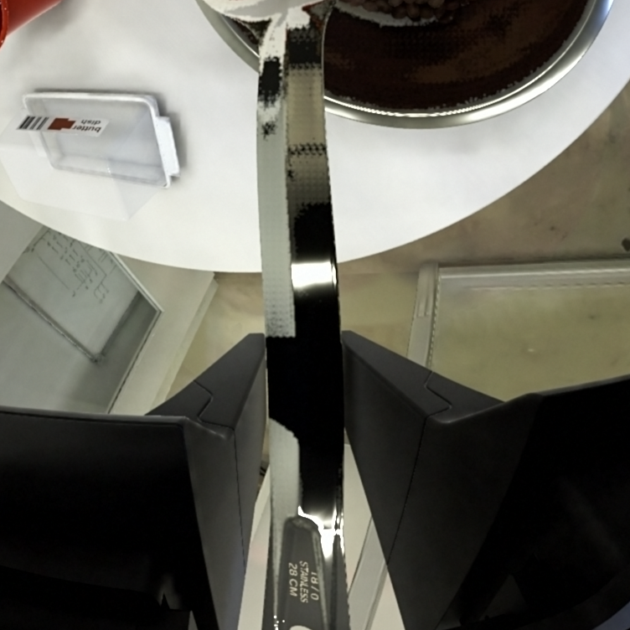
From the fingertips, how far forward (along the gripper axis) is the container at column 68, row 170?
A. 11 centimetres
B. 24 centimetres
B. 24 centimetres

Which direction along the image's vertical axis must the gripper shift to point at the container?
A. down
B. up
B. up

What planar nudge makes the fingers point straight at the silver bowl at column 444, row 67?
A. right 9 centimetres / down 10 centimetres
B. left 9 centimetres / down 10 centimetres
C. left 9 centimetres / up 10 centimetres
D. right 9 centimetres / up 10 centimetres
D. right 9 centimetres / up 10 centimetres

how far do I still have to push forward to be even with the silver bowl at column 444, row 67
A. 13 centimetres
B. 6 centimetres
A. 13 centimetres

Horizontally speaking, is the container right of the tool tip?
A. Yes
B. No
B. No

